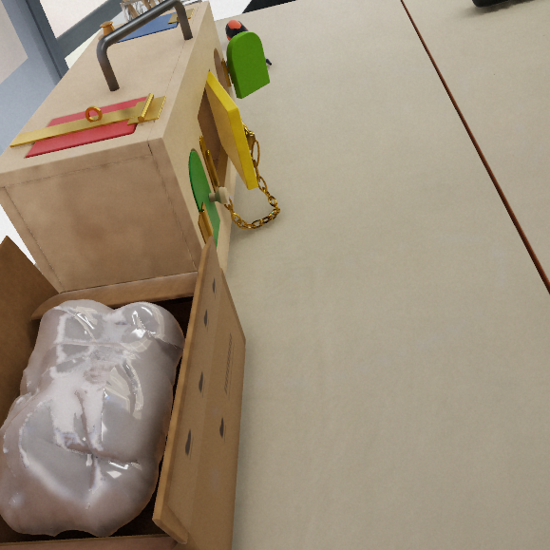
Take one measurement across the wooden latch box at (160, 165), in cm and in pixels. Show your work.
Actual size ≈ 18.1 cm
Edge pixels: (56, 85), (242, 228)
Size in the image = √((242 − 56)² + (228 − 85)²) = 235 px
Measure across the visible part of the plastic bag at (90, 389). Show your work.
Actual size ≈ 10.5 cm
Edge pixels: (64, 530), (106, 306)
Size in the image = √((106 − 64)² + (530 − 306)²) = 228 px
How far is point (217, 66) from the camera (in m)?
0.552
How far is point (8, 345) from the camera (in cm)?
28.8
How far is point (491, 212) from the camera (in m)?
0.399
